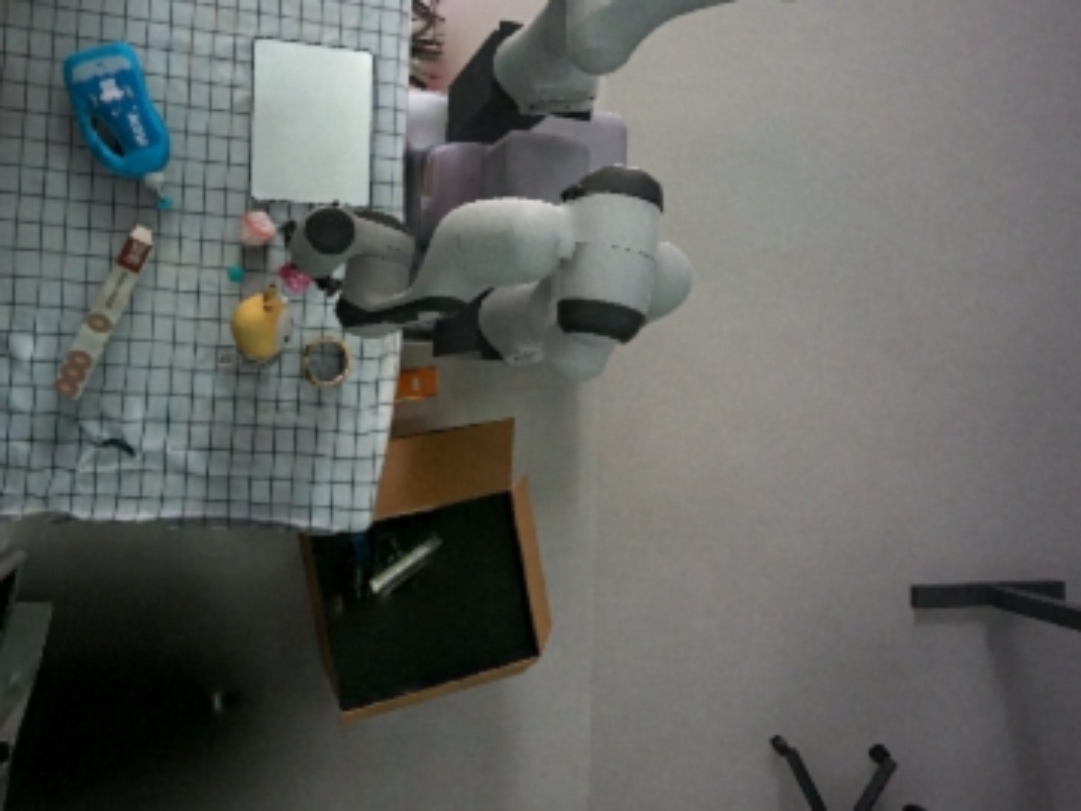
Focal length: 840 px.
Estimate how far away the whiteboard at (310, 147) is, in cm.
156.7
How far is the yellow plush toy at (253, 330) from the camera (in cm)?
138.6
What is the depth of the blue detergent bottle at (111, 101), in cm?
135.7
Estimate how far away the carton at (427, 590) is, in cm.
199.5
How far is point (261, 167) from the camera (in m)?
1.54
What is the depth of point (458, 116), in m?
1.89
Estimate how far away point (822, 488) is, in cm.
261.3
